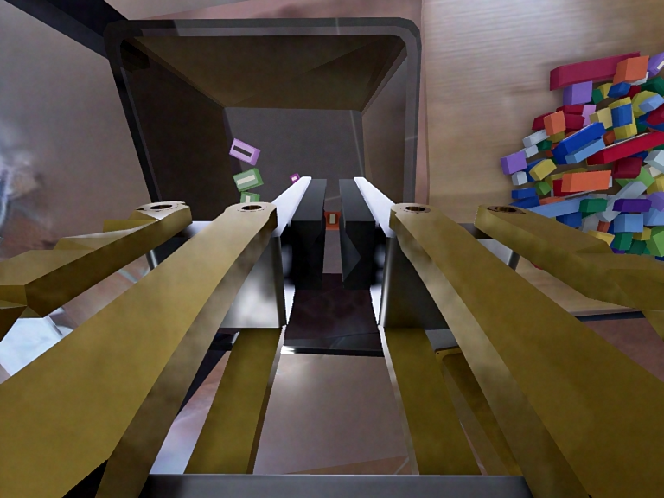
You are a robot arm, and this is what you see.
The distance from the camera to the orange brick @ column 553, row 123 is 21.5 cm.
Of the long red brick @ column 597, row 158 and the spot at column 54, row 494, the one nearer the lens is the spot at column 54, row 494.
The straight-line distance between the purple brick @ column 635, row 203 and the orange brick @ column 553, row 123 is 10.7 cm.
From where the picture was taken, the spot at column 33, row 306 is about 2.5 cm away.
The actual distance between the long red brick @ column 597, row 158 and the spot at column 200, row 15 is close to 38.3 cm.
